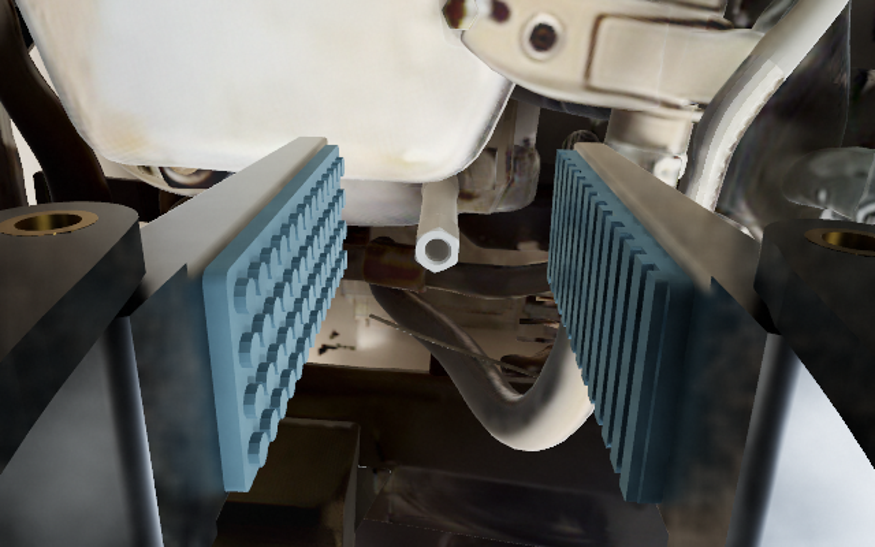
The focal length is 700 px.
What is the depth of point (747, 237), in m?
0.065
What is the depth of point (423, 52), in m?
0.182
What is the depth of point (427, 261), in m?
0.190
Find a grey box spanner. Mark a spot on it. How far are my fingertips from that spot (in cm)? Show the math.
Where the fingertips would meet: at (449, 215), depth: about 11.4 cm
Grey box spanner: at (446, 234), depth: about 18.7 cm
Ahead = object depth - fingertip depth = 18.7 - 11.4 = 7.3 cm
Right of the fingertips: about 0.0 cm
Down from the fingertips: about -0.1 cm
Total distance = sqrt(ahead^2 + right^2 + down^2) = sqrt(7.3^2 + 0.0^2 + (-0.1)^2) = 7.3 cm
